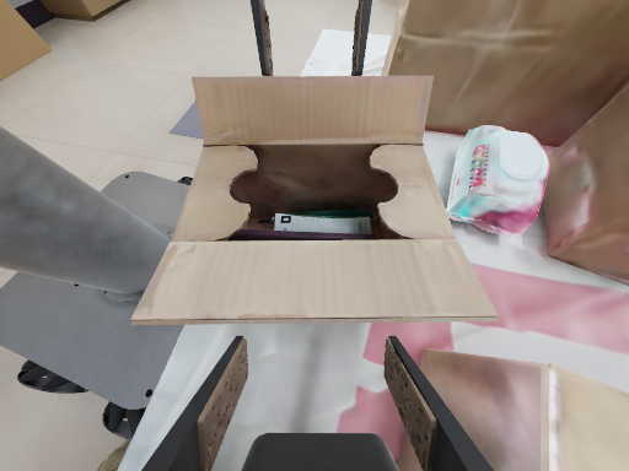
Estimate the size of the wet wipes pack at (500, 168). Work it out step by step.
Physical span: about 14.3 cm
Edges: (486, 230), (510, 131)
Apparent span = sqrt((510 - 486)^2 + (230 - 131)^2) = 102 px
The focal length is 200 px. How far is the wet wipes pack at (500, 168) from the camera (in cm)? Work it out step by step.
Depth = focal length * physical span / apparent span = 200 * 14.3 / 102 = 28.0 cm
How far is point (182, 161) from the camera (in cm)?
105.3
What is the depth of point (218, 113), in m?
0.181
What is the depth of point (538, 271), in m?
0.281
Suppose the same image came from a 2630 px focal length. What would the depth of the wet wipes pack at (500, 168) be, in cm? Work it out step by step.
Depth = focal length * physical span / apparent span = 2630 * 14.3 / 102 = 368.7 cm
